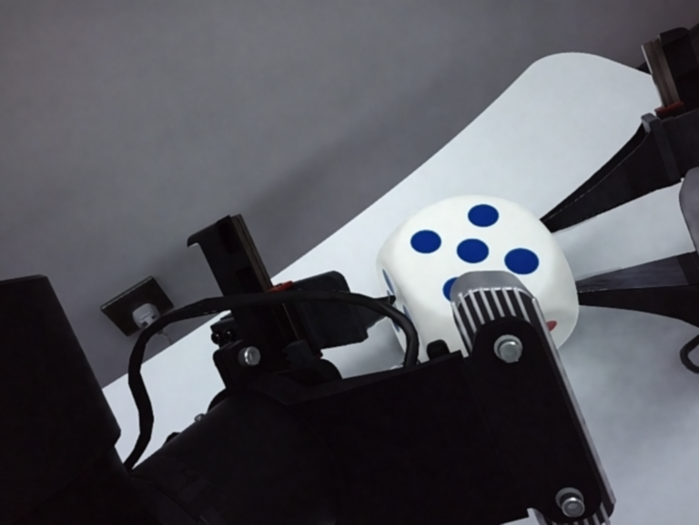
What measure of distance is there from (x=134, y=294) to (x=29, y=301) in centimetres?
67.3

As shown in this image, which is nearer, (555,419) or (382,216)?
(555,419)

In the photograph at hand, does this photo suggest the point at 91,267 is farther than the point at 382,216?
Yes

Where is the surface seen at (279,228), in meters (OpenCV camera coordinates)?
(-0.125, -0.061, 0.849)

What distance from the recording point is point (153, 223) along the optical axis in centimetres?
67.3

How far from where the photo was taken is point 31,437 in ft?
0.290

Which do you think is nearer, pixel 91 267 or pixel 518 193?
pixel 518 193

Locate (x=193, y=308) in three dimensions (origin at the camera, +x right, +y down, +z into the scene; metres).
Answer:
(-0.048, 0.014, 0.145)

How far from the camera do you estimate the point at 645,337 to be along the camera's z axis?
294 mm

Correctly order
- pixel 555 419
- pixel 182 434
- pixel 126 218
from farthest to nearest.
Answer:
pixel 126 218 → pixel 182 434 → pixel 555 419

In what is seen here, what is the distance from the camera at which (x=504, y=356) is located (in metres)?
0.118

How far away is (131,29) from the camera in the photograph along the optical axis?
51.0 cm

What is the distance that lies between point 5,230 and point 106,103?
0.189 meters

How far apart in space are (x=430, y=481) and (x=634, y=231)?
0.958ft

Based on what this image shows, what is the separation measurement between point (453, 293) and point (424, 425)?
0.122 feet

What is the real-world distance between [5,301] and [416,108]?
2.885 feet

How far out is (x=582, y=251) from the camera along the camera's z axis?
1.111 feet

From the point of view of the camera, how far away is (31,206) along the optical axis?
55.2 centimetres

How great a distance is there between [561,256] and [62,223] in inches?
23.01

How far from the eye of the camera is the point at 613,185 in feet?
0.733

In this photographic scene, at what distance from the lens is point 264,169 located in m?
0.744

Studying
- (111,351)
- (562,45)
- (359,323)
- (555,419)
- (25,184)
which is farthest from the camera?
(562,45)

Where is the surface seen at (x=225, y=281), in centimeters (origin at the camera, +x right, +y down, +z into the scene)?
(-4.5, 0.7, 17.2)
